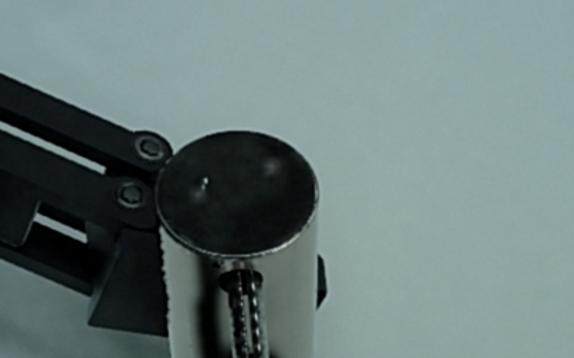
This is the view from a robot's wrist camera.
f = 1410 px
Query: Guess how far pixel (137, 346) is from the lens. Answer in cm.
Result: 22.8 cm
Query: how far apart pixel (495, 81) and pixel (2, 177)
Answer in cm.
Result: 10.8 cm
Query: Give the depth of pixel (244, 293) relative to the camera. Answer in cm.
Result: 16.6 cm
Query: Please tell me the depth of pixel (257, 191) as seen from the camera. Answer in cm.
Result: 16.6 cm
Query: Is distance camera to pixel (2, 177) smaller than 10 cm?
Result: no
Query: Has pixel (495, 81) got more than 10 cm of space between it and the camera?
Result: yes
